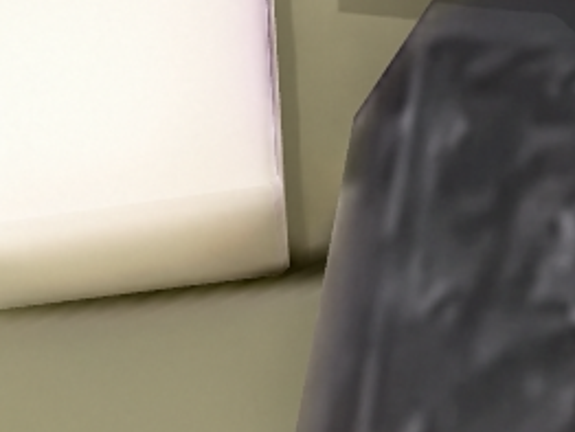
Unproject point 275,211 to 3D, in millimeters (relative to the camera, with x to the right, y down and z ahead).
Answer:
(-2, -1, 155)

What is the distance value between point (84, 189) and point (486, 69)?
0.206 ft

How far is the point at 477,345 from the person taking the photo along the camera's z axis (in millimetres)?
161

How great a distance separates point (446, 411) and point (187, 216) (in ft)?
0.13

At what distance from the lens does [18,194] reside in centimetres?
14.9

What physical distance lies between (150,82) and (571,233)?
0.191 feet

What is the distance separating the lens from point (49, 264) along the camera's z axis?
0.522 feet

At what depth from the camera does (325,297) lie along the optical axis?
0.16m

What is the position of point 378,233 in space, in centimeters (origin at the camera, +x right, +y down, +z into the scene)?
(1.2, 0.2, 16.9)

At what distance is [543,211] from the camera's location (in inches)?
6.68

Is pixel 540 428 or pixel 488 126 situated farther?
pixel 488 126

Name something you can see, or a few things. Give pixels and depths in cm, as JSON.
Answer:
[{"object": "white block", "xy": [130, 1], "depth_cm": 16.3}]

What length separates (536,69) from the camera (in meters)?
0.18

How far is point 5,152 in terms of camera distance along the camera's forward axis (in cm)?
15.2

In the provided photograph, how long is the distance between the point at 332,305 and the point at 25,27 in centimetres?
5.4

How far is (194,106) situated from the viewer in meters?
0.15
